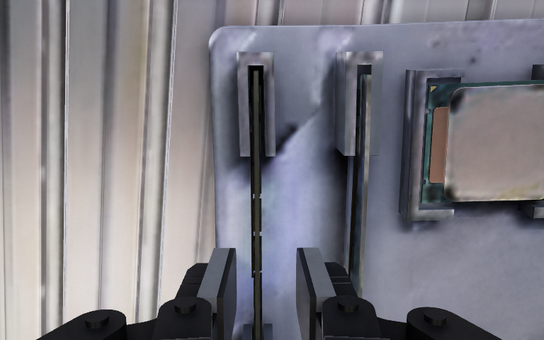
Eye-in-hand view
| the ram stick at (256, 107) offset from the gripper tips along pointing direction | 0.6 in |
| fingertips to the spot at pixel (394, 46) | 3.9 in |
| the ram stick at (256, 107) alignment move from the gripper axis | 0.1 in to the left and 2.1 in up |
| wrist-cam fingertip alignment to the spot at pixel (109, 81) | 2.4 in to the left and 2.4 in up |
